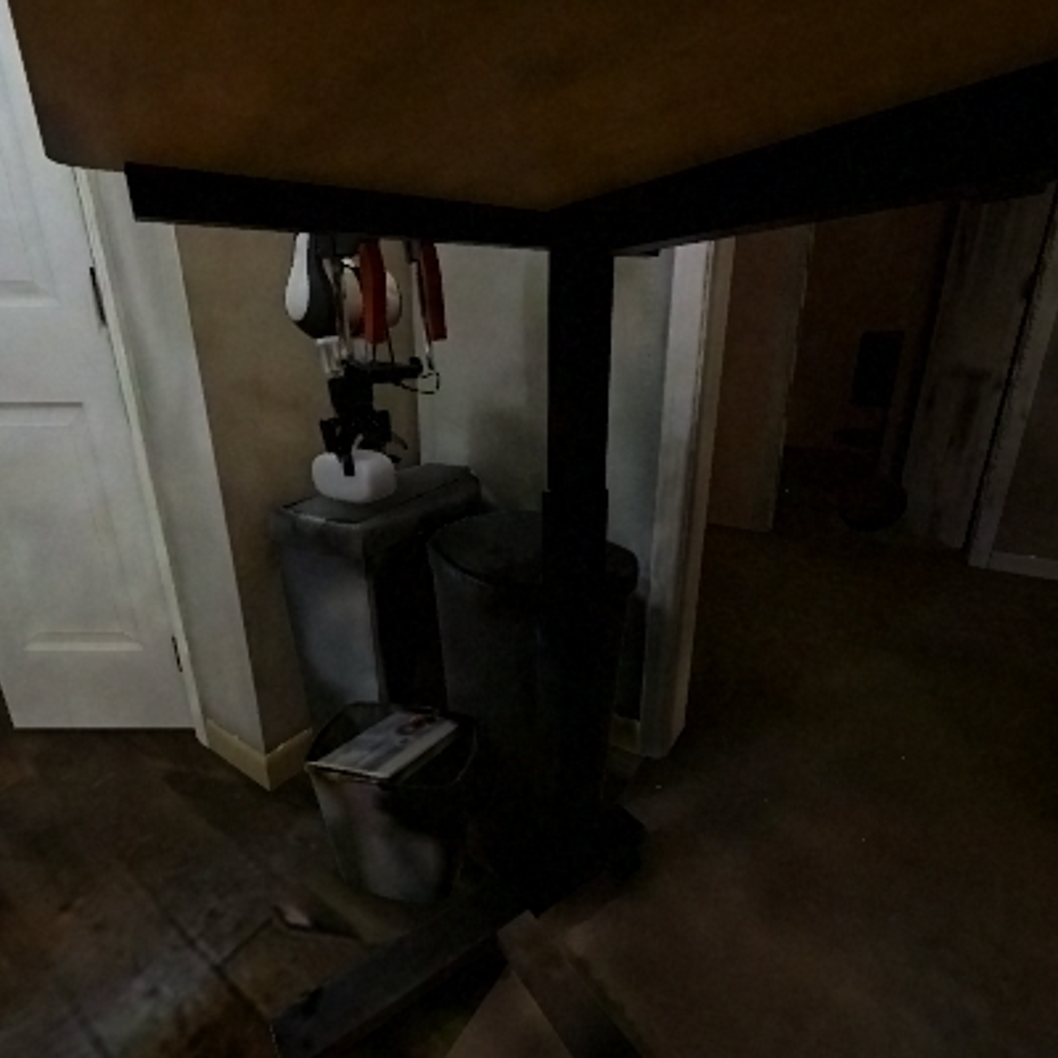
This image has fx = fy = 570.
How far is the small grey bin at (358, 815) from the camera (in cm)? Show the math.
Actual size: about 25.0 cm
Opposite edges: (314, 790), (467, 810)
Size in the image = sqrt((467 - 314)^2 + (810 - 790)^2) = 154 px
Distance from the camera = focal length * actual size / size in the image = 570 * 25.0 / 154 = 92.5 cm
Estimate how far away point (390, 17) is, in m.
0.25
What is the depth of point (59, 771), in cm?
129.0
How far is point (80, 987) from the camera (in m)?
0.85
